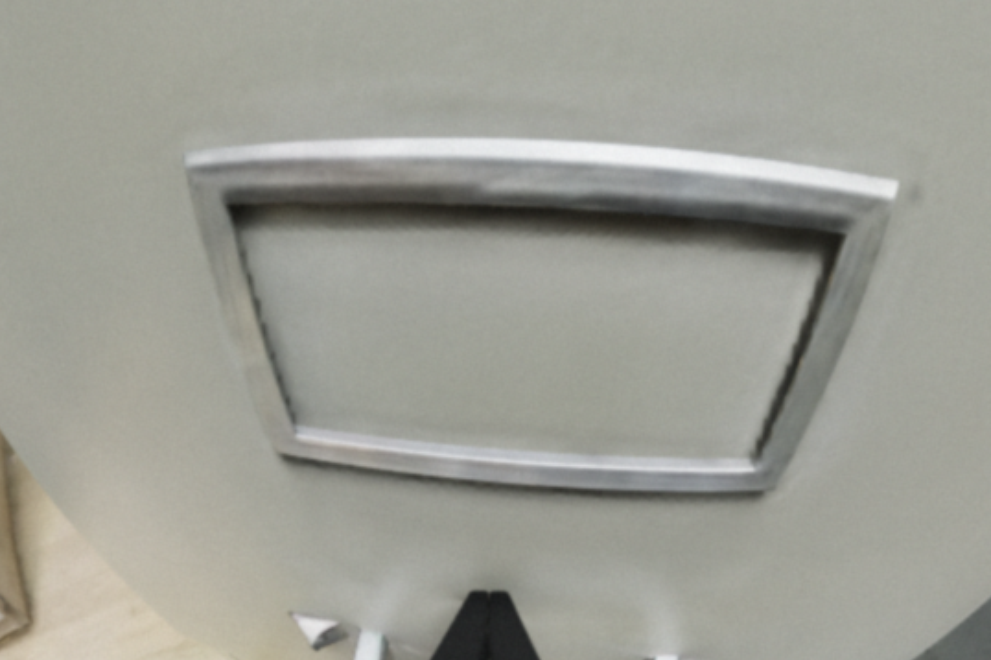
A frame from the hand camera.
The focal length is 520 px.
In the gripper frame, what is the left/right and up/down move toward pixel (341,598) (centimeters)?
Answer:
Left 4.0 cm, down 1.5 cm
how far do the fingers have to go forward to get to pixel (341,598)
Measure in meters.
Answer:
0.010 m
